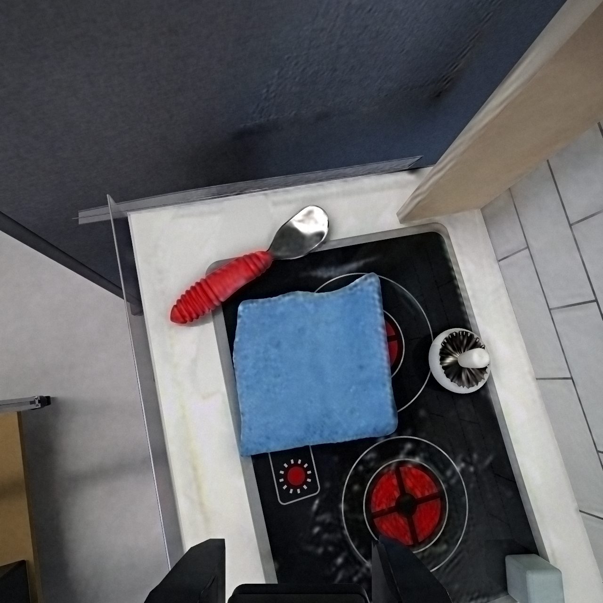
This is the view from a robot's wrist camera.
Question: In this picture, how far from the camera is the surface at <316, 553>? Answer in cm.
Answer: It's about 24.8 centimeters away.

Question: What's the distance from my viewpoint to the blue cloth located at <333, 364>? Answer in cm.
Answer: 26.6 centimeters from the camera.

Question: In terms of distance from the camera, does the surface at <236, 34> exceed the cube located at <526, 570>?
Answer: yes

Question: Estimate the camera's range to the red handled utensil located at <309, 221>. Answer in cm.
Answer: Depth: 28.9 centimeters.

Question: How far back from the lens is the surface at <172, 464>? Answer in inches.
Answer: The surface at <172, 464> sits about 9.9 inches away.

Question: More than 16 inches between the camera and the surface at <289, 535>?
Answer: no

